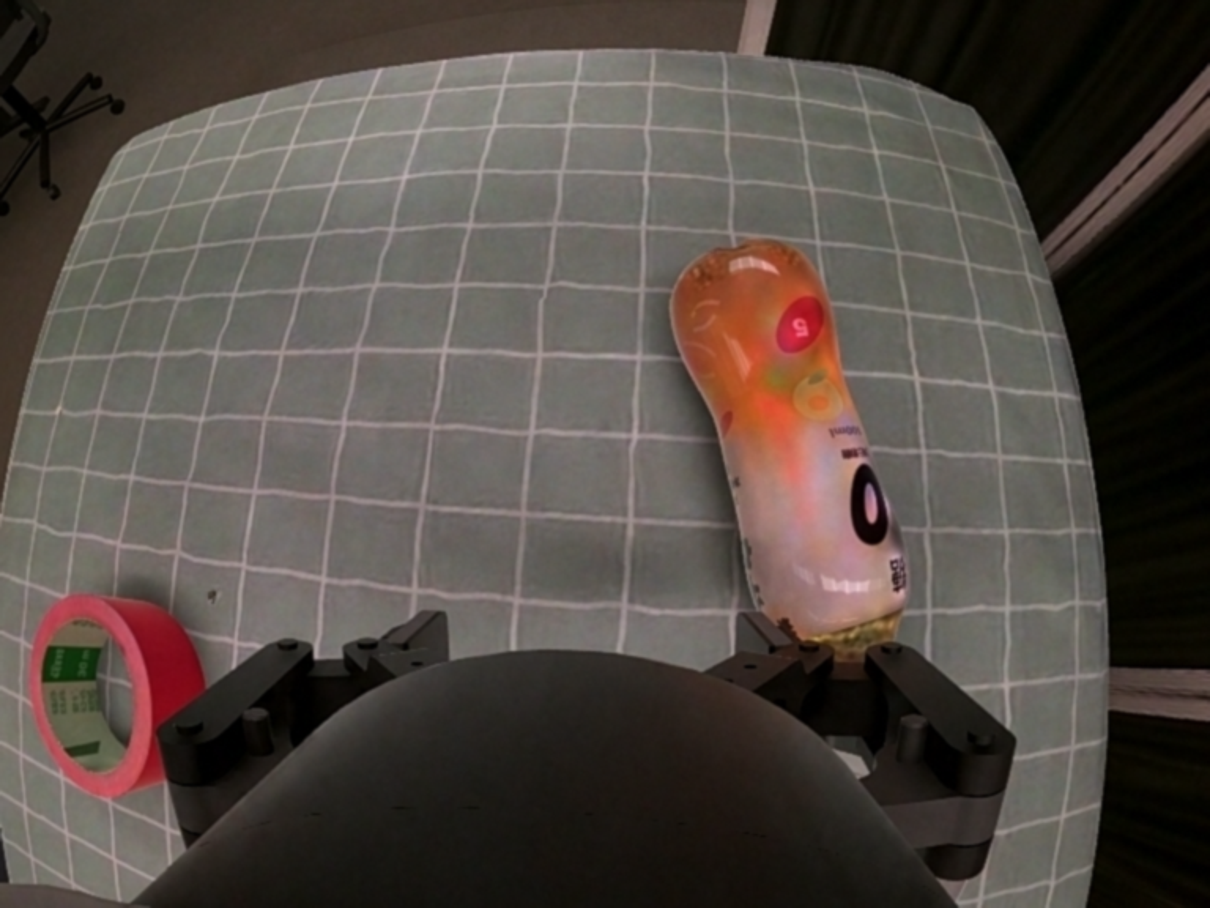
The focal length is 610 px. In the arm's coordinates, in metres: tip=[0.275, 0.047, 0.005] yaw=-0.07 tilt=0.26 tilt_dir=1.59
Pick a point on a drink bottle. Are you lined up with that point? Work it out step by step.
Drink bottle: at (741, 300)
Going straight down, the gripper lands at: (600, 633)
Gap right in the image ≈ 0.055 m
Gap up in the image ≈ 0.124 m
Image right, in the arm's axes = (cos(yaw), sin(yaw)) = (cos(-0.07), sin(-0.07)) = (0.998, -0.070)
Image up, in the arm's axes = (-sin(yaw), cos(yaw)) = (0.070, 0.998)
Move = gap right × image right + gap up × image up = 0.055 × (0.998, -0.070) + 0.124 × (0.070, 0.998) = (0.064, 0.120) m
New position = tip + move = (0.275, 0.047) + (0.064, 0.120) = (0.339, 0.167) m
Length of the move = √(0.064² + 0.120²) = 0.136 m
Lined up (within 0.02 m)? 0.136 ≥ 0.02, so no
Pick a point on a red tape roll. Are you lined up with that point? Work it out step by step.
Red tape roll: at (62, 661)
Going straight down, the gripper lands at: (600, 633)
Gap right in the image ≈ -0.291 m
Gap up in the image ≈ -0.041 m
Image right, in the arm's axes = (cos(yaw), sin(yaw)) = (cos(-0.07), sin(-0.07)) = (0.998, -0.070)
Image up, in the arm's axes = (-sin(yaw), cos(yaw)) = (0.070, 0.998)
Move = gap right × image right + gap up × image up = -0.291 × (0.998, -0.070) + (-0.041) × (0.070, 0.998) = (-0.293, -0.021) m
New position = tip + move = (0.275, 0.047) + (-0.293, -0.021) = (-0.018, 0.026) m
Length of the move = √((-0.293)² + (-0.021)²) = 0.294 m
Lined up (within 0.02 m)? 0.294 ≥ 0.02, so no
